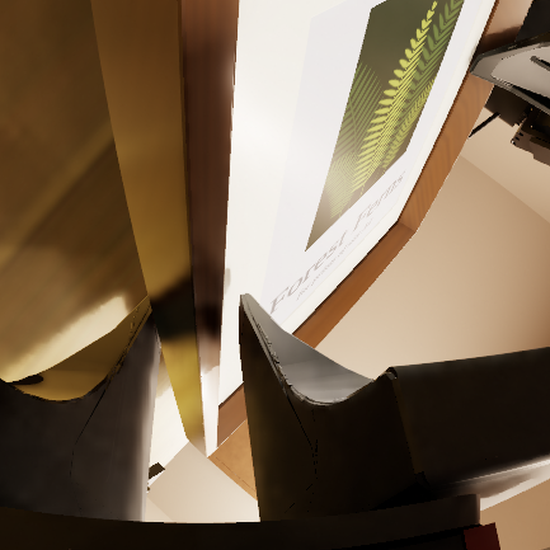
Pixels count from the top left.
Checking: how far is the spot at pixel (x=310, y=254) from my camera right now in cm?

around 21.9 cm

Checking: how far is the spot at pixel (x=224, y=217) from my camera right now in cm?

around 7.8 cm

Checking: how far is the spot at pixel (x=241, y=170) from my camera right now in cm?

around 11.1 cm

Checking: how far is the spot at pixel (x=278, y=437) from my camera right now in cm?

around 8.6 cm

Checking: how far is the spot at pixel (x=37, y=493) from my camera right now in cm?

around 4.5 cm

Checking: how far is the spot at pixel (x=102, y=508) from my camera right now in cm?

around 7.3 cm

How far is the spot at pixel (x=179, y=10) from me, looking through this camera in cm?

around 4.1 cm

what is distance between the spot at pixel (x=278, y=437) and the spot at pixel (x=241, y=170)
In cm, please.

around 6.0 cm

